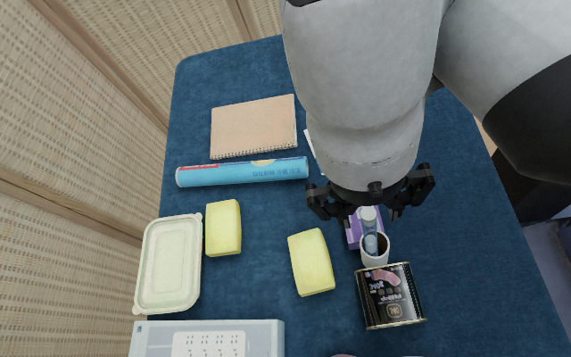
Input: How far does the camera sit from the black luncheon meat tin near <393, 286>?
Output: The scene depth at the black luncheon meat tin near <393, 286> is 53.1 centimeters.
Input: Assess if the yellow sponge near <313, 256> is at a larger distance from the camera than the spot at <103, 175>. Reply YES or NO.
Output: NO
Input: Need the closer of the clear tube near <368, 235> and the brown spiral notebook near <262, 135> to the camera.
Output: Between the clear tube near <368, 235> and the brown spiral notebook near <262, 135>, the one more in the foreground is the clear tube.
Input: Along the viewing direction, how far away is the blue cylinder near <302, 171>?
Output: The blue cylinder near <302, 171> has a depth from the camera of 67.5 centimeters.
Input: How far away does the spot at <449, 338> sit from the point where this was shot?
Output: From where the picture was taken, the spot at <449, 338> is about 52.5 centimeters away.
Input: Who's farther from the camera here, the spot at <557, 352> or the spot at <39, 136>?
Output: Measured from the camera, the farther of the spot at <557, 352> and the spot at <39, 136> is the spot at <39, 136>.
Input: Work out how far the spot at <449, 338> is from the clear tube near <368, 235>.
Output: The vector from the spot at <449, 338> to the clear tube near <368, 235> has a length of 23.0 centimeters.
